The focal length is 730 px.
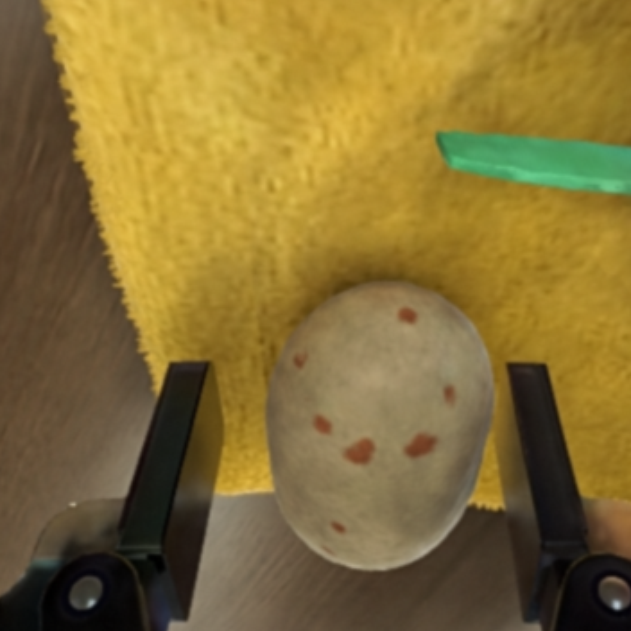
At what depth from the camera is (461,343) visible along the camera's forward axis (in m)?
0.111

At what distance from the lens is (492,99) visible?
10.5cm

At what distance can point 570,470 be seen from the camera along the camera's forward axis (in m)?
0.110

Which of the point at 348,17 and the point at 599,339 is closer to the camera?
the point at 348,17

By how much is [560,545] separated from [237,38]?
8.1 centimetres

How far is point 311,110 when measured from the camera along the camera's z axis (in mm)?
105

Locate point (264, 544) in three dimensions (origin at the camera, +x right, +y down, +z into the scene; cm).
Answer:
(-1.5, 7.0, 23.7)

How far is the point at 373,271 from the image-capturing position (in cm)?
13.2

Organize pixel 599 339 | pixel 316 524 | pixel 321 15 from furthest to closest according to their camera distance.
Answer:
pixel 599 339 → pixel 316 524 → pixel 321 15

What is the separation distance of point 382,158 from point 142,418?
0.117 metres

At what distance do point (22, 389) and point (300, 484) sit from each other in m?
0.104

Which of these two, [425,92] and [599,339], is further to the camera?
[599,339]

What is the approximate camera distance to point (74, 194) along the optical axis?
154 millimetres

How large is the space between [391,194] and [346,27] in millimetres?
31

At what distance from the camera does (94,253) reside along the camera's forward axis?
0.165 m

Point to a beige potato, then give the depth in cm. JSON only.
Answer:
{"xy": [388, 418], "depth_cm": 10.6}

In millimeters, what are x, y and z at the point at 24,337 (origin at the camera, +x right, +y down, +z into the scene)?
(-69, 5, 183)

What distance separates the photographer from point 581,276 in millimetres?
137
